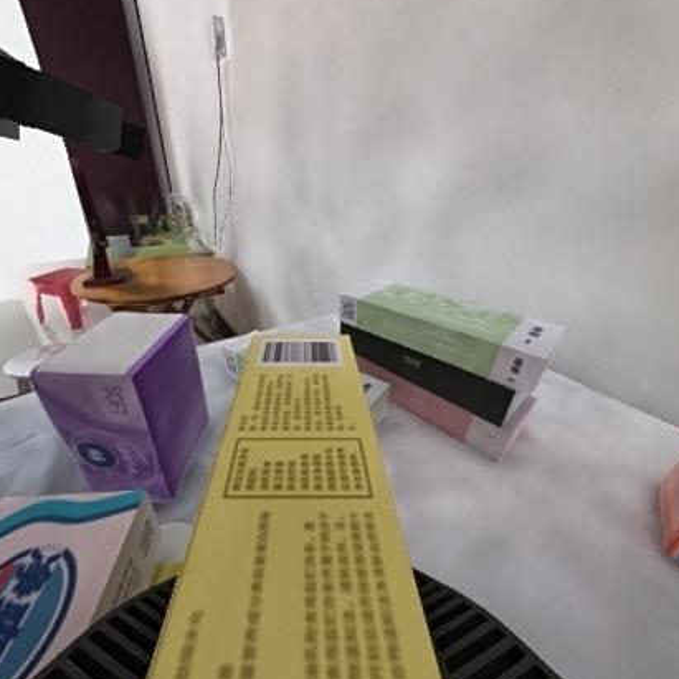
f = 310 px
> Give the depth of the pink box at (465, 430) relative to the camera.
About 299mm.
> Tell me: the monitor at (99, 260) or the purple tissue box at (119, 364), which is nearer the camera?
The purple tissue box.
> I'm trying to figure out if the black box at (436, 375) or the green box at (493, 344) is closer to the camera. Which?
The green box.
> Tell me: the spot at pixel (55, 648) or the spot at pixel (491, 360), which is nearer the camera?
The spot at pixel (55, 648).
